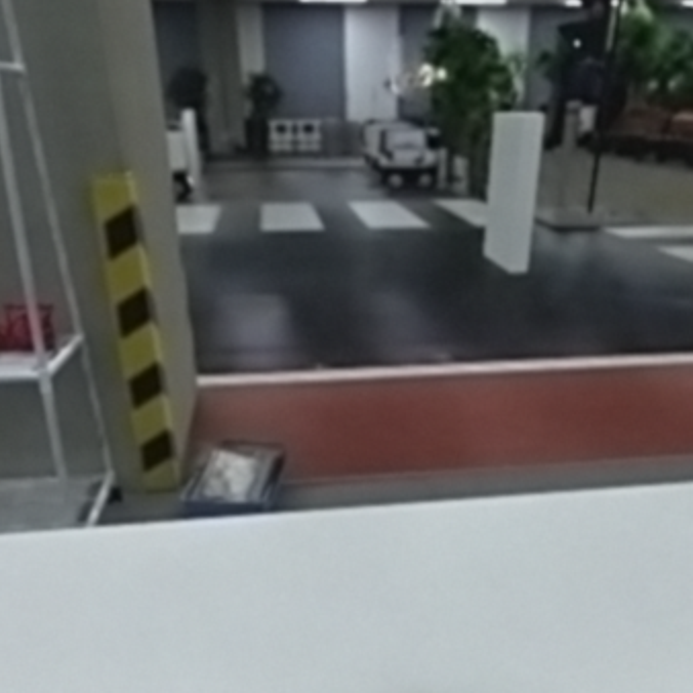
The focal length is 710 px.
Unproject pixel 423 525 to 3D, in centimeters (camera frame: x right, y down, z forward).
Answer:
(2.8, 7.0, 25.2)

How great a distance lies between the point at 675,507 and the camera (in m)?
0.26

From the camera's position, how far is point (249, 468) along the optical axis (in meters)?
1.82

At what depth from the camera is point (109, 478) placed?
5.954 ft

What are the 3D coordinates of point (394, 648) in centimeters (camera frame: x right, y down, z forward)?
(1.4, 8.9, 18.9)

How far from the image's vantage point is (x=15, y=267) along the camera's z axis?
1.72 meters

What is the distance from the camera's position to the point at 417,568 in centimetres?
22.6

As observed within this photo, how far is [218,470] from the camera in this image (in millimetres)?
1818

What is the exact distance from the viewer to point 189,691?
6.86 inches

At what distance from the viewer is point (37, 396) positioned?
1811 millimetres

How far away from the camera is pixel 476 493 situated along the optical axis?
6.130 ft

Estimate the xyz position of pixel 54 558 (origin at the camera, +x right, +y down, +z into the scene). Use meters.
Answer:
(-0.100, 0.076, 0.235)
